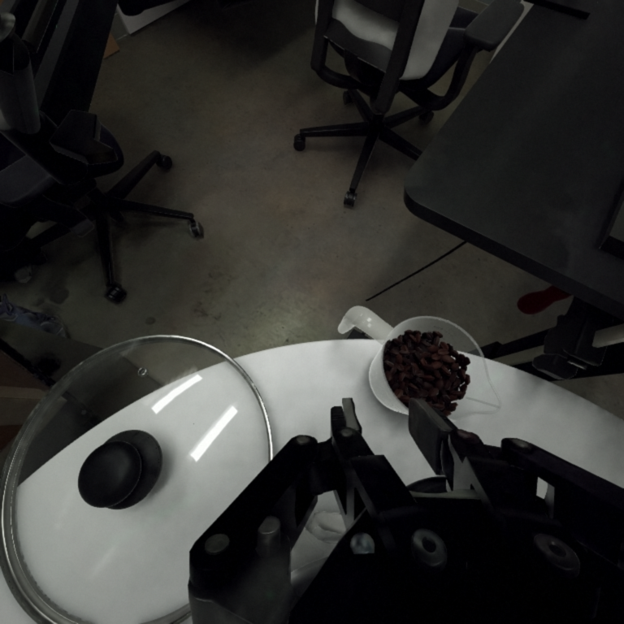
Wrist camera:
What is the depth gap between the gripper fingertips and the spot at x=496, y=96, along the approach direction only (cm)?
Approx. 15.2 centimetres.
Please estimate how far the clear measuring cup @ x=478, y=395 lies ahead of the gripper tips along its pointing axis. Report lengths in cm.
5.5 centimetres from the fingertips.
my fingertips and the spot at x=378, y=411, less than 30 centimetres apart? Answer yes or no.
yes
What vertical jog, in the gripper's frame, puts the fingertips in line with the spot at x=496, y=96 (cm)?
Shift 26.9 centimetres up to line up.
Robot, how far are your fingertips from the spot at x=81, y=3 (cm)?
33.9 centimetres.
Give the horizontal offset in the image from the fingertips to the clear measuring cup @ x=478, y=395. Report lengths in cm.
Around 8.9 centimetres to the right.
Does the spot at x=496, y=96 lie left or right of the jaws?
Going by the photo, right.
